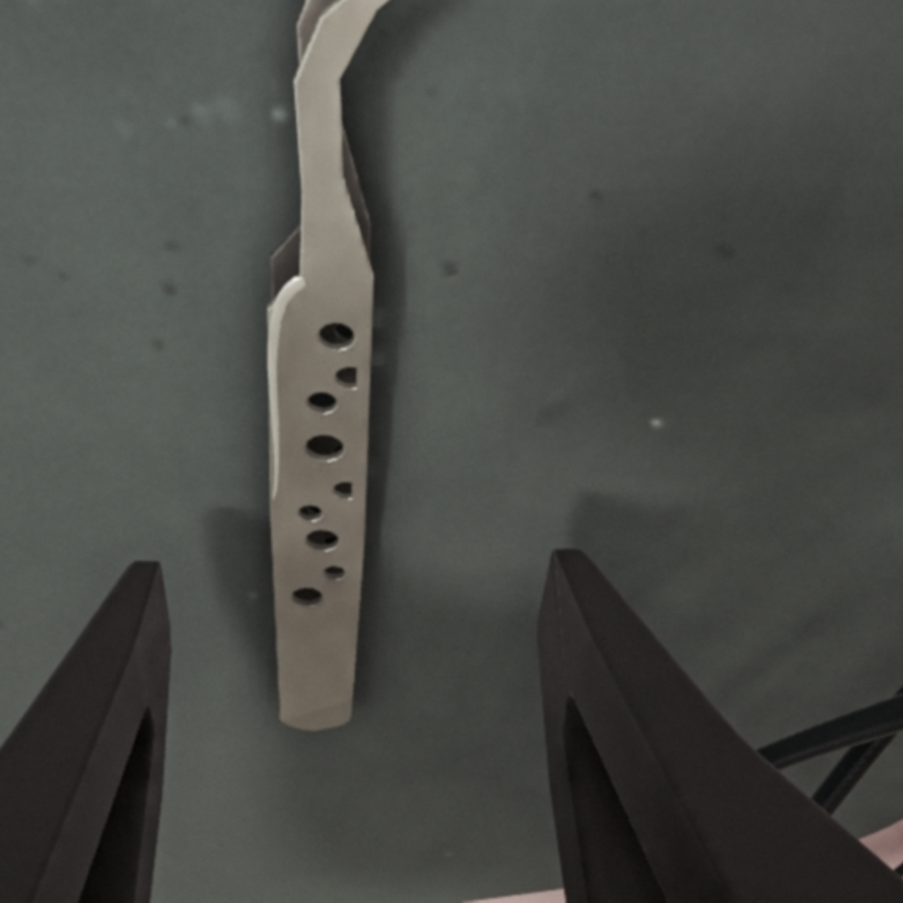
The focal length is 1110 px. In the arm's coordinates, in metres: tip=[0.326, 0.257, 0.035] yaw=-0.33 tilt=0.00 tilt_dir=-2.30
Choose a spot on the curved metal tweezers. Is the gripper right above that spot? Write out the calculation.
Curved metal tweezers: pixel (330, 577)
Spot straight below the gripper: (351, 531)
Gap right in the picture ≈ -0.002 m
Gap up in the picture ≈ -0.010 m
Picture right, in the arm's axes = (cos(yaw), sin(yaw)) = (cos(-0.33), sin(-0.33)) = (0.946, -0.324)
Picture up, in the arm's axes = (-sin(yaw), cos(yaw)) = (0.324, 0.946)
Move = gap right · picture right + gap up · picture up = -0.002 · (0.946, -0.324) + (-0.010) · (0.324, 0.946) = (-0.005, -0.009) m
New position = tip + move = (0.326, 0.257) + (-0.005, -0.009) = (0.321, 0.248) m
Distance to move = √((-0.005)² + (-0.009)²) = 0.010 m
Lined up (within 0.02 m)? 0.010 < 0.02, so yes
